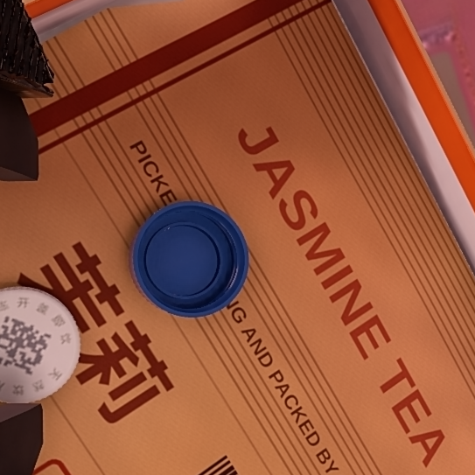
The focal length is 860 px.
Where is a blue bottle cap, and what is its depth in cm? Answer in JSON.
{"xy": [173, 242], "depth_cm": 24.7}
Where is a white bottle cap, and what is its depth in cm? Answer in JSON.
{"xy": [12, 358], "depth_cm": 22.1}
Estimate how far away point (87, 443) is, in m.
0.241
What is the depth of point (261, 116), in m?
0.259
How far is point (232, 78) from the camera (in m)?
0.255
